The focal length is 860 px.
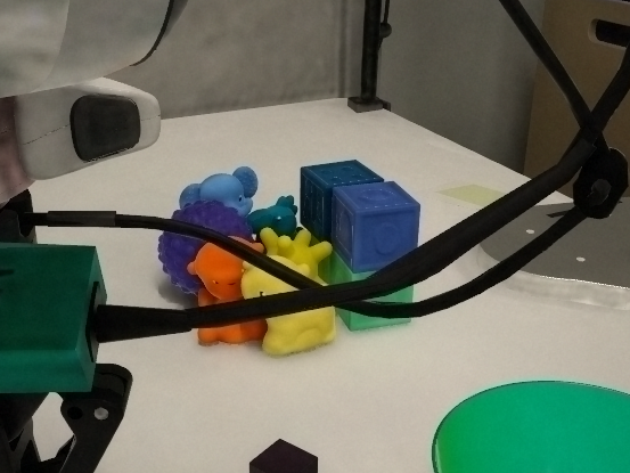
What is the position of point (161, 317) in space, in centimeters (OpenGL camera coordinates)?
(-4.1, -2.2, -22.6)

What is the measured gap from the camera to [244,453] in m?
0.555

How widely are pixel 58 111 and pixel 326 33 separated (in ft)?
3.461

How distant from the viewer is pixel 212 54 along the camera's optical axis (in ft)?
4.060

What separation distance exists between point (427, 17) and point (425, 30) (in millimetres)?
22

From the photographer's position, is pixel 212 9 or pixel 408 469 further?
pixel 212 9

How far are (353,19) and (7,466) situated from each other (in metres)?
1.091

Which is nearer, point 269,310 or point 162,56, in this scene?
point 269,310

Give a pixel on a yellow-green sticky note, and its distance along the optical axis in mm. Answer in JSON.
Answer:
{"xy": [464, 196], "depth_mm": 974}

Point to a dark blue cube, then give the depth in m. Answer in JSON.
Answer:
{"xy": [312, 201], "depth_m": 0.727}

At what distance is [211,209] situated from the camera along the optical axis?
2.348ft

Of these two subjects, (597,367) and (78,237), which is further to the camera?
(78,237)

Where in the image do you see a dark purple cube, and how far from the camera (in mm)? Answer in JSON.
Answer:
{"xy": [296, 467], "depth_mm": 425}

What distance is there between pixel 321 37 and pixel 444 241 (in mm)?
1124

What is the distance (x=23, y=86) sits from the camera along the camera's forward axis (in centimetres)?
19.5

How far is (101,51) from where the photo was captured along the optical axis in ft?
0.640

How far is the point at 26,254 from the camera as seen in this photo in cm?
23.5

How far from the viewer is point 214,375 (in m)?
0.637

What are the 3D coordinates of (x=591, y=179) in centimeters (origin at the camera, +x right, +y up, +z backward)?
(7.3, 1.5, -22.7)

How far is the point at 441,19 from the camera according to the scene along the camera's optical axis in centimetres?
153.2
